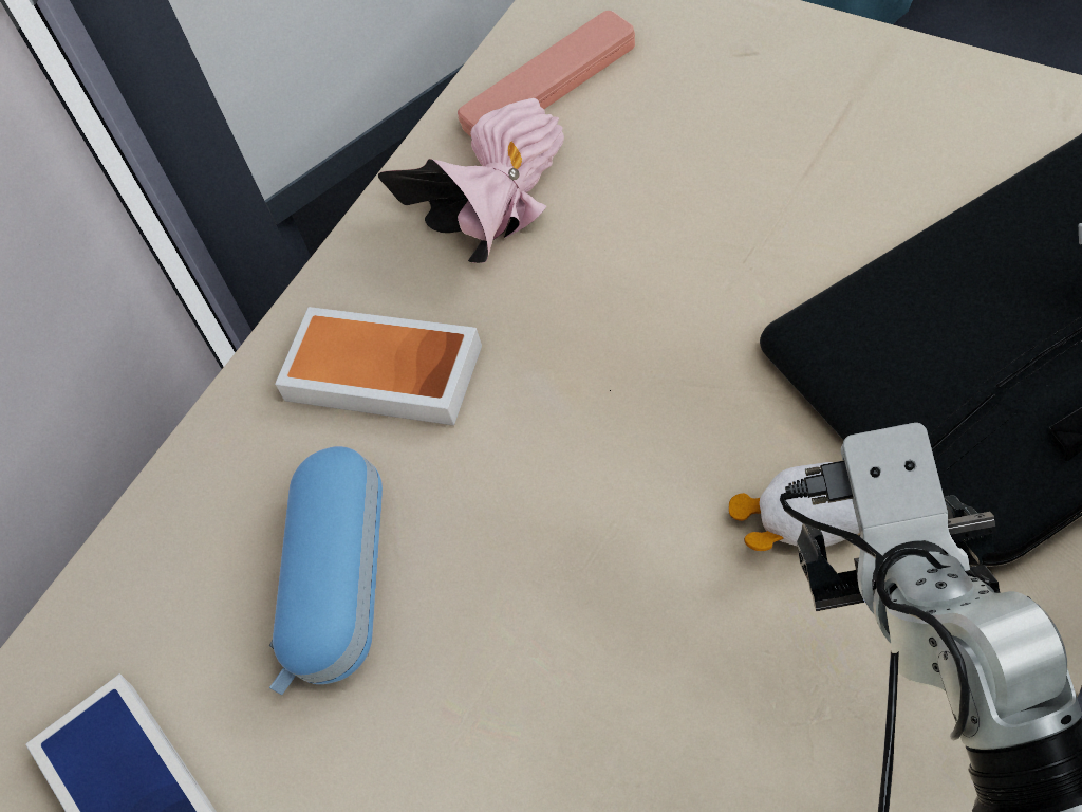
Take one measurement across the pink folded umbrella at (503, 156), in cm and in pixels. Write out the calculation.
Real span ≈ 15.9 cm
Opposite edges: (426, 222), (551, 116)
Span in the image = √((551 - 426)² + (222 - 116)²) = 164 px
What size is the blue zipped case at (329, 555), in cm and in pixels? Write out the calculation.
Real span ≈ 19.9 cm
Opposite edges: (316, 683), (342, 446)
Span in the image = √((342 - 316)² + (683 - 446)²) = 238 px
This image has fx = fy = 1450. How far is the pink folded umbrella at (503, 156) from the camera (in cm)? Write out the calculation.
Depth = focal length · real span / span in the image = 1450 · 15.9 / 164 = 140.6 cm
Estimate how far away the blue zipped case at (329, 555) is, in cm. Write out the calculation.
Depth = focal length · real span / span in the image = 1450 · 19.9 / 238 = 121.2 cm
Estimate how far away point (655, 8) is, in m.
1.540
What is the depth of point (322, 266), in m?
1.416
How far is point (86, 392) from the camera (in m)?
1.701
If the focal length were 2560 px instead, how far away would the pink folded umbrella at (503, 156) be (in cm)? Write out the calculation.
Depth = focal length · real span / span in the image = 2560 · 15.9 / 164 = 248.2 cm
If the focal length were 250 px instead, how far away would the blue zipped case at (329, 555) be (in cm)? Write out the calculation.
Depth = focal length · real span / span in the image = 250 · 19.9 / 238 = 20.9 cm
